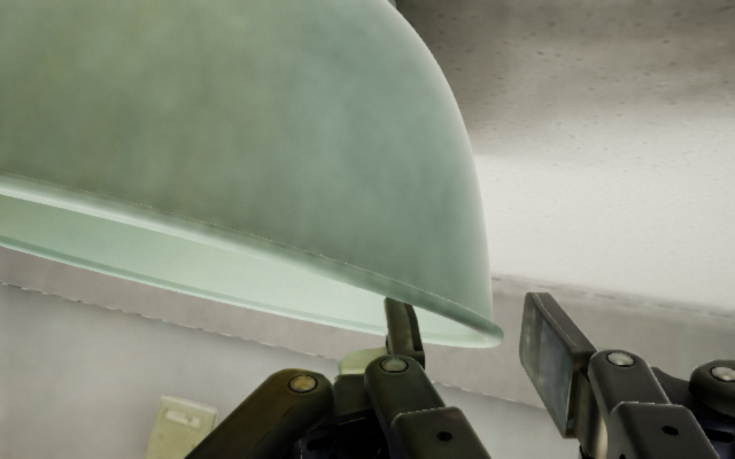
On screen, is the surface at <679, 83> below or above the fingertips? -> above
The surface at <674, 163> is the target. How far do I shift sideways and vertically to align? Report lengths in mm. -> right 94, up 30
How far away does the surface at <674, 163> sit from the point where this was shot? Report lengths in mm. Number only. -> 236
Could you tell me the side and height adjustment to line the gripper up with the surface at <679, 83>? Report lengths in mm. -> right 67, up 63
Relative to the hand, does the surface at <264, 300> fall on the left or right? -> left
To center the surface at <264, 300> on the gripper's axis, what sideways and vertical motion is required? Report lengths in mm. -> left 66, down 22
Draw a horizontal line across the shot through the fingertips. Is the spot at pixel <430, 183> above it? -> yes
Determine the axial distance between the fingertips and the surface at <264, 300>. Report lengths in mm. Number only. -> 68
